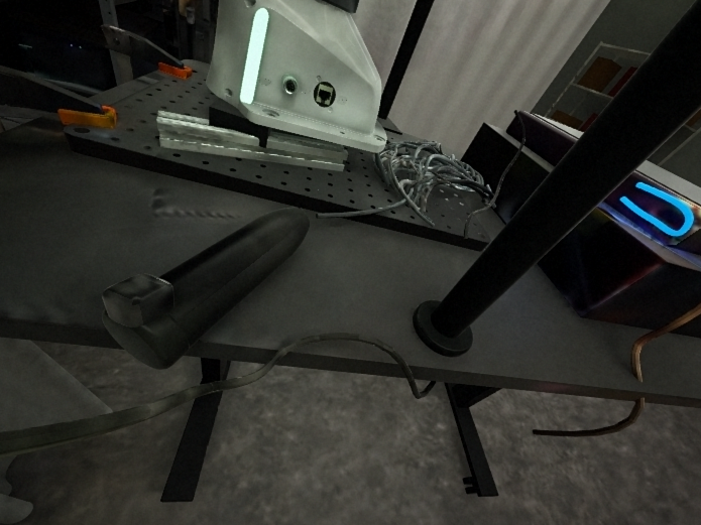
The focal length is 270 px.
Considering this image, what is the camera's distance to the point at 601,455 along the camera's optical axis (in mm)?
1237

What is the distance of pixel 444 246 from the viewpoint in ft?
1.092

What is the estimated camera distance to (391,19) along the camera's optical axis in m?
1.691

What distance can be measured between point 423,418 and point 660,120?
3.926 feet

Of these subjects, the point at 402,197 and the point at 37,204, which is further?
the point at 402,197

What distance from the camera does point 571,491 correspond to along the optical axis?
106.6 centimetres

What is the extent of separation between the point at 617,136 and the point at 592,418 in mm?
1902

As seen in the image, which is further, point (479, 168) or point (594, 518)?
point (594, 518)

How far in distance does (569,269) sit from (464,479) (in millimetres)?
980

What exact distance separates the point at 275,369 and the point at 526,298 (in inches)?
36.74

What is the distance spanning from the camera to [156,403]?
8.3cm

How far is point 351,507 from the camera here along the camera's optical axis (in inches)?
31.29

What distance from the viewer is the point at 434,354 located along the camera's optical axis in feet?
0.683

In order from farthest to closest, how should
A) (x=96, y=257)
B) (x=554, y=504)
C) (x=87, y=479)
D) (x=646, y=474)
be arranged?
(x=646, y=474) > (x=554, y=504) > (x=87, y=479) > (x=96, y=257)

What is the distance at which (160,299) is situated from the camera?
0.378ft

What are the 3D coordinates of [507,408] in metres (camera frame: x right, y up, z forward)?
(0.730, -0.685, 1.249)

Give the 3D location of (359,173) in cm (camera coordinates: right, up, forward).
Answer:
(1.2, 11.7, 36.5)
